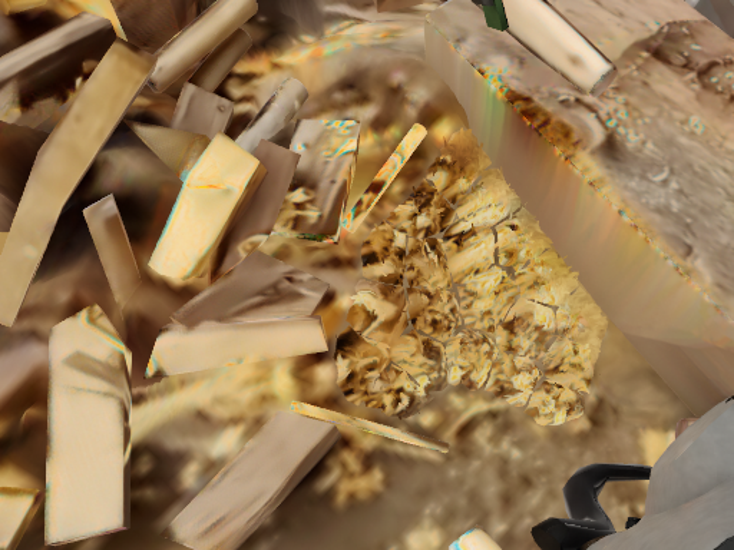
- Range to the surface at x=617, y=192?
- 63.6 centimetres
- What's the depth of the yellow stick at x=412, y=143 in this frame?
- 74.7 centimetres
- Tell me how far into the scene the surface at x=387, y=297 sits, measured from the camera.
- 72.3 centimetres
- What depth would a depth sensor at the camera report for the surface at x=559, y=36?
- 65.4 centimetres
- How far is the surface at x=579, y=357 from where the picture was taken?
- 72.4 centimetres
- At what distance from the camera does the surface at x=598, y=301 appear?
- 75.6 centimetres
- Estimate how far from the lens the surface at x=581, y=384 is.
- 72.2 centimetres
- Give me the depth of the surface at x=360, y=280.
- 72.5 centimetres
